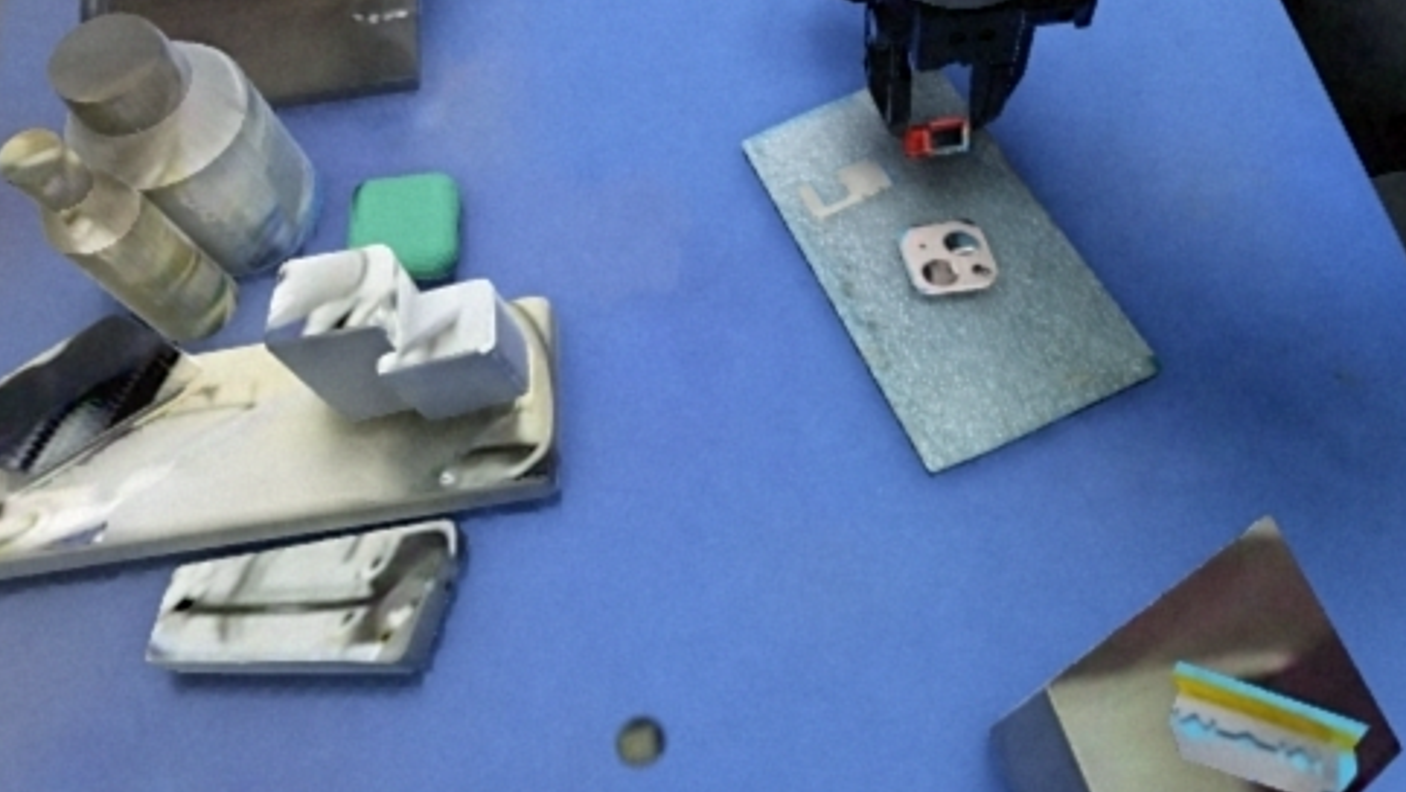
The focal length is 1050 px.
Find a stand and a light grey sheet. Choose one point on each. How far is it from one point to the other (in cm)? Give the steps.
Stand: at (321, 18), depth ≈ 50.3 cm
Light grey sheet: at (997, 359), depth ≈ 41.9 cm
Difference across the image ≈ 34.7 cm
Depth difference = 50.3 - 41.9 = 8.4 cm
Straight-line distance = √(difference across the image² + depth difference²) = √(34.7² + 8.4²) = 35.7 cm
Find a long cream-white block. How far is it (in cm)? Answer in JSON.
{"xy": [449, 414], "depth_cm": 38.7}
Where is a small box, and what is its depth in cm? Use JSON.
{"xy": [1116, 773], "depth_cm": 26.2}
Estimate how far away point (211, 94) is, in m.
0.39
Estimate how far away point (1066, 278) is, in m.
0.43
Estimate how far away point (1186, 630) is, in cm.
27.6
